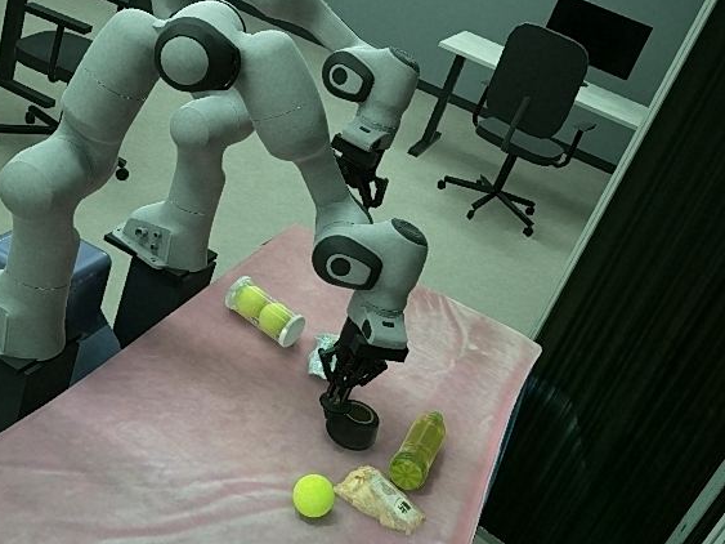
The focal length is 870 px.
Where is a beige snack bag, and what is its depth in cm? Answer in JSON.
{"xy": [377, 493], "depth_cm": 147.1}
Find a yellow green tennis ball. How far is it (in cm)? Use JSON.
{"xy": [309, 490], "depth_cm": 137.3}
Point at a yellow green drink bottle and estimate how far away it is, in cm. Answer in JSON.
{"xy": [430, 441], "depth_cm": 158.5}
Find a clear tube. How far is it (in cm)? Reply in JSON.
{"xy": [254, 299], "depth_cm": 181.1}
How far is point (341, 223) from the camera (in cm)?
139.5
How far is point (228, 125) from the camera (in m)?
1.781
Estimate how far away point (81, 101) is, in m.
1.294
